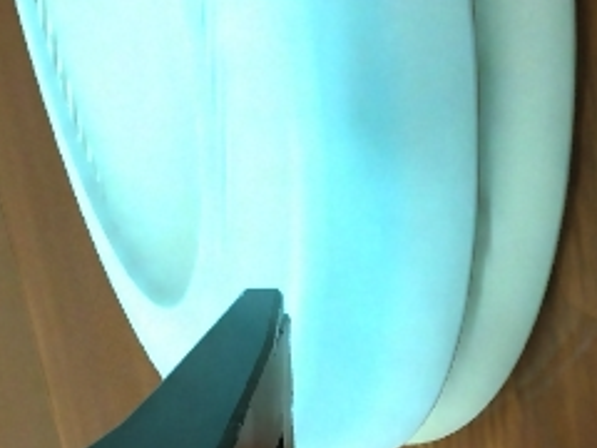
closer to camera (the spot at x=242, y=284 vs the spot at x=38, y=362) - The spot at x=242, y=284.
depth reading for the spot at x=451, y=416 - 0.19m.
camera range to the spot at x=314, y=446 - 0.20m.
